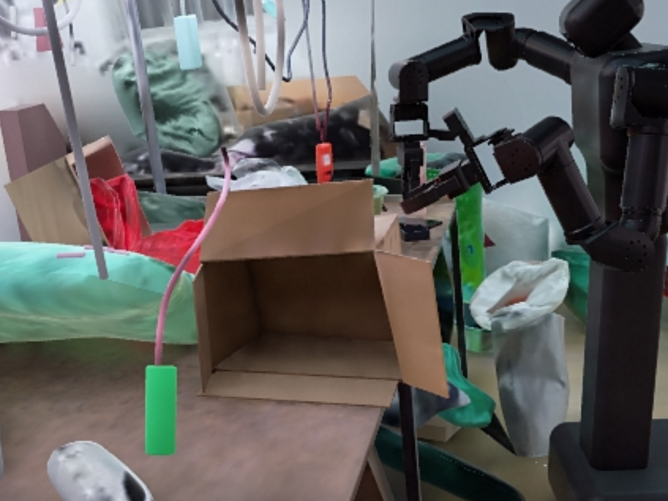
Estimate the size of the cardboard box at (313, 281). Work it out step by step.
Real size ≈ 35.2 cm
Edge pixels: (306, 185), (323, 404)
Size in the image = sqrt((323 - 306)^2 + (404 - 185)^2) = 220 px
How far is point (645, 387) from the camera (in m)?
2.104
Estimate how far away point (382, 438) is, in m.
2.341
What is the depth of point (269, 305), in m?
1.706
